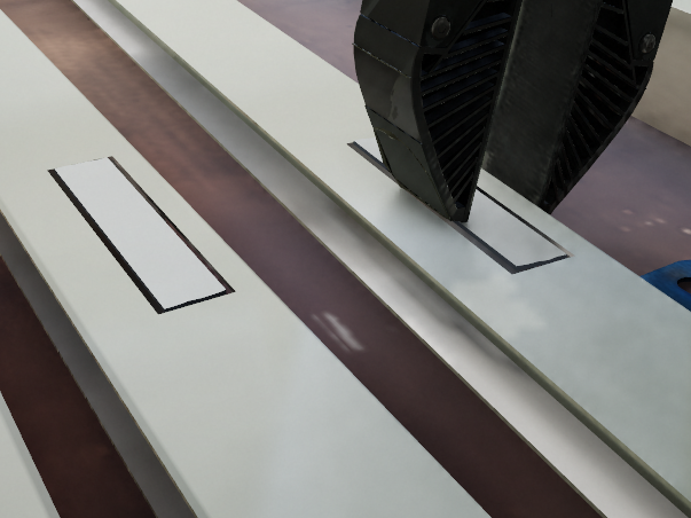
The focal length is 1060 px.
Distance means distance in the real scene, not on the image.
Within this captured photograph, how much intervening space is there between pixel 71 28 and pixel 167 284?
0.780 ft

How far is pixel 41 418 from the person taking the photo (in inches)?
8.59

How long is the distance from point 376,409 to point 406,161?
0.077 meters

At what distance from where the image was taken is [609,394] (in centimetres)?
19.4

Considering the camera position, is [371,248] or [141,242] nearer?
[141,242]

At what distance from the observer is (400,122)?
0.778 ft

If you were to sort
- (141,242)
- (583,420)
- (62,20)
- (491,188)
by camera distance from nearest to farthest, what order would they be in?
(583,420), (141,242), (491,188), (62,20)

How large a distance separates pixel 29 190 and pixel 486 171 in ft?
0.379

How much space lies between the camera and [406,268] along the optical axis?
0.878 feet

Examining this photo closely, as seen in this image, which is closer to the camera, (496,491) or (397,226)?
(496,491)

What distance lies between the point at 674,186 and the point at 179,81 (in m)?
0.174

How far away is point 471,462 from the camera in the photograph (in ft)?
0.679

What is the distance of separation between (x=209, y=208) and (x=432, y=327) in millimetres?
84

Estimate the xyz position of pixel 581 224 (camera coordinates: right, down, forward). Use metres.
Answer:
(0.065, -0.010, 0.291)

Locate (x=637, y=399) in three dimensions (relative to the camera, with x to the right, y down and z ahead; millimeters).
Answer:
(54, 26, 193)

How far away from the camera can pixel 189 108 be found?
35.6 centimetres

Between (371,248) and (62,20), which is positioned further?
(62,20)

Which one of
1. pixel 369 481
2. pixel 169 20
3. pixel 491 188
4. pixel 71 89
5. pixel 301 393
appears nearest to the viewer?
pixel 369 481

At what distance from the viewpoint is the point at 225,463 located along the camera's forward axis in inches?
7.02

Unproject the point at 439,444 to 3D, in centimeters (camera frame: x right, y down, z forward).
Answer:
(1.9, 3.7, 21.2)

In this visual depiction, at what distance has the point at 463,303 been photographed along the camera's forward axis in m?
0.221

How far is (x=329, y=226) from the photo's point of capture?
28.6 cm

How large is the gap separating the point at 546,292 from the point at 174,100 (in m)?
0.183
